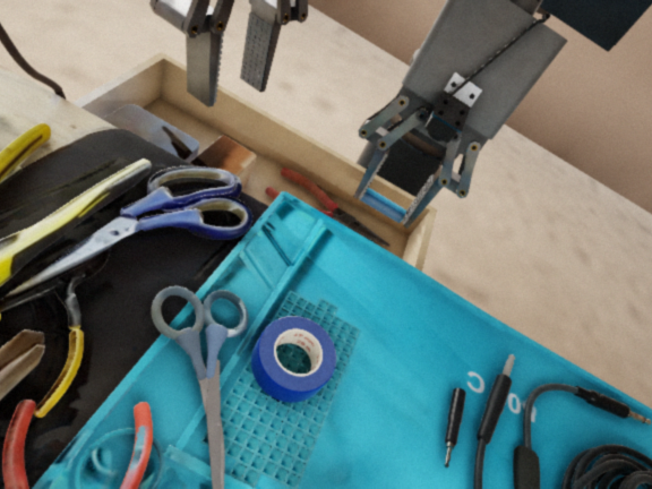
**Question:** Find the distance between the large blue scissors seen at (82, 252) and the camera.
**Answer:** ~11.7 in

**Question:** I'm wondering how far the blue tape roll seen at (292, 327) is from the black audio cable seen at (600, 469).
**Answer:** ~10.2 in

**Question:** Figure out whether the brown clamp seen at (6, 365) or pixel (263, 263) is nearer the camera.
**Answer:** The brown clamp seen at (6, 365)

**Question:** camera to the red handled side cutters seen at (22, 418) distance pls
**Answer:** ~9.0 in

